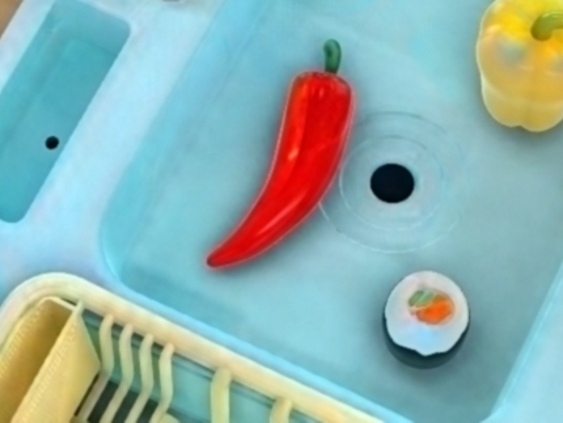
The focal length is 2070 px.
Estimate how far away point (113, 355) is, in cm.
76.6
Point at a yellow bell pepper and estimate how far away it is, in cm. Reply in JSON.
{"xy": [534, 37], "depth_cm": 79.7}
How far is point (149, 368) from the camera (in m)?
0.75
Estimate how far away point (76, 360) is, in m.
0.75
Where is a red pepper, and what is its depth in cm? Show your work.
Position in the image: (316, 146)
Opposite edges: (275, 154), (332, 181)
Span in pixels = √((332 - 275)² + (181 - 154)²) = 63 px
Actual span ≈ 2.5 cm
Distance from the camera = focal length · actual span / span in pixels = 2070 · 2.5 / 63 = 82.1 cm
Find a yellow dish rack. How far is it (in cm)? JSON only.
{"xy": [12, 366], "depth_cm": 74.4}
